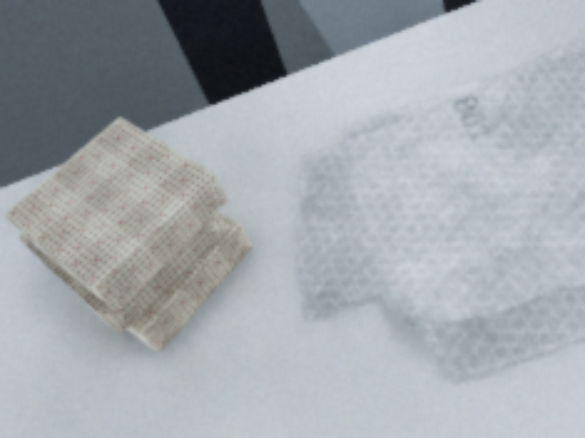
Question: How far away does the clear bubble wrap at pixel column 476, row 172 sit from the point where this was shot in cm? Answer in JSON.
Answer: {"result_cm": 52.0}

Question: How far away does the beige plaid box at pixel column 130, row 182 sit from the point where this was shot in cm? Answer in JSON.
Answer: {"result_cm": 48.8}

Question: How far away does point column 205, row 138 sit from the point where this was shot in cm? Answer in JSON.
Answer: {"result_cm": 63.1}

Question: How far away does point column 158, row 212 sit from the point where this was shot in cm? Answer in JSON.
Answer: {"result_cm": 46.6}

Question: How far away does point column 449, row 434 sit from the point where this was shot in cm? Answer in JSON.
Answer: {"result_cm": 43.0}

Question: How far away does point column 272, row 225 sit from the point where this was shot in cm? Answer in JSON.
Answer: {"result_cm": 55.6}

